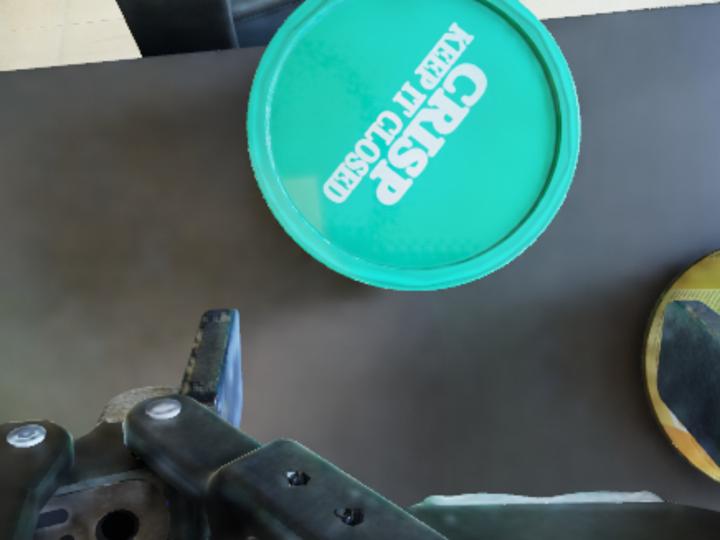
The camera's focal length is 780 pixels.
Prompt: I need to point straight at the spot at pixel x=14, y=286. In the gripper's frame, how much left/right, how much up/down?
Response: Left 0.128 meters and down 0.027 meters

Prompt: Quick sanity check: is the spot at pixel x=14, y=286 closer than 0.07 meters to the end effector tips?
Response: No

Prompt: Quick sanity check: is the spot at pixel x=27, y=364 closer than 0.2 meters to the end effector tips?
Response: Yes

